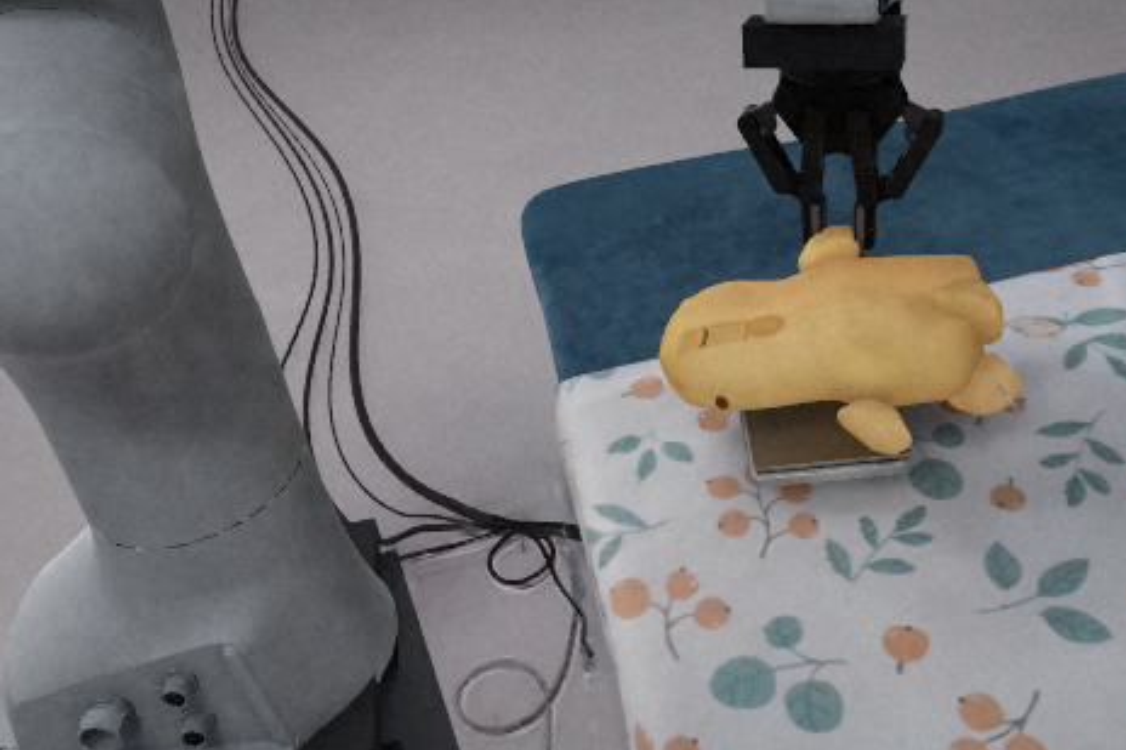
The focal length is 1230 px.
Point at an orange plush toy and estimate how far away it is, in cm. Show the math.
Location: (804, 353)
Endpoints: (691, 296), (1021, 378)
Apparent size = √((1021 - 691)² + (378 - 296)²) = 340 px
Physical size ≈ 20.2 cm
Depth = focal length × physical size / apparent size = 1230 × 20.2 / 340 = 73.1 cm
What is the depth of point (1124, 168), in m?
1.032
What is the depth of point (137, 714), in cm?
62.1
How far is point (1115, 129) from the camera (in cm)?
108.9
